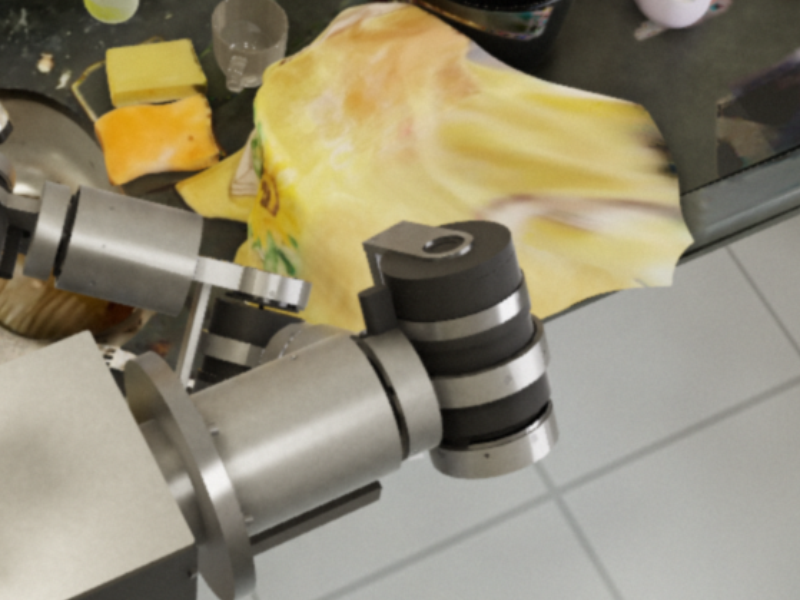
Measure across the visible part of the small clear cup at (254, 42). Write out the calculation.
Physical span: about 7.4 cm
Edges: (213, 42), (286, 42)
Span in pixels = 286 - 213 = 73 px
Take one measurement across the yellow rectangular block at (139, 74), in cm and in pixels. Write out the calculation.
Physical span: about 9.5 cm
Edges: (107, 79), (200, 67)
Span in pixels = sqrt((200 - 107)^2 + (79 - 67)^2) = 94 px
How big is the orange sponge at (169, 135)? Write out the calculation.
Physical span: about 11.0 cm
Edges: (101, 148), (210, 128)
Span in pixels = sqrt((210 - 101)^2 + (148 - 128)^2) = 111 px
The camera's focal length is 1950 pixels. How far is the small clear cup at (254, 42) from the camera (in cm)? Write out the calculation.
Distance from the camera = focal length * physical span / span in pixels = 1950 * 7.4 / 73 = 197.7 cm
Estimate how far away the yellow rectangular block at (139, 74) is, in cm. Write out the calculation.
Distance from the camera = focal length * physical span / span in pixels = 1950 * 9.5 / 94 = 197.1 cm
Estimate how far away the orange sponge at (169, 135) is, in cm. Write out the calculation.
Distance from the camera = focal length * physical span / span in pixels = 1950 * 11.0 / 111 = 193.2 cm
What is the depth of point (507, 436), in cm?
133.7
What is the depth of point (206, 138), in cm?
195.8
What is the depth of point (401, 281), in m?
1.305
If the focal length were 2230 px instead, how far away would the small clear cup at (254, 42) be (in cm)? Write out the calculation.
Distance from the camera = focal length * physical span / span in pixels = 2230 * 7.4 / 73 = 226.1 cm
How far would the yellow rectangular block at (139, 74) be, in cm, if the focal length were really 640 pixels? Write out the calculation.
Distance from the camera = focal length * physical span / span in pixels = 640 * 9.5 / 94 = 64.7 cm
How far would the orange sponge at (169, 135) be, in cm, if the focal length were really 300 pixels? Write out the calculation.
Distance from the camera = focal length * physical span / span in pixels = 300 * 11.0 / 111 = 29.7 cm
